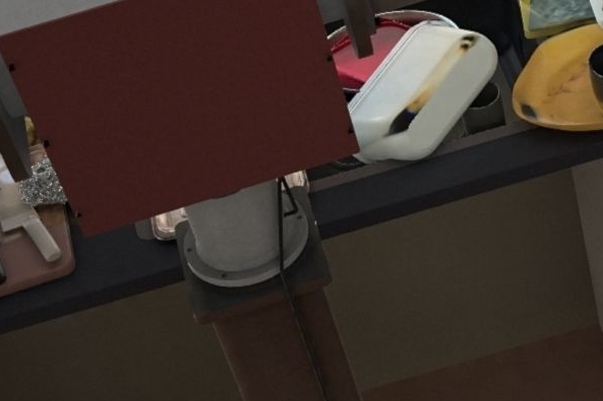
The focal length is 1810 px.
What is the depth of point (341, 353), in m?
2.029
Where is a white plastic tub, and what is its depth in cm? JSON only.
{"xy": [384, 124], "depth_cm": 239.3}
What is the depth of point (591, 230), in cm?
318.3
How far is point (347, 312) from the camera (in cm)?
331.1
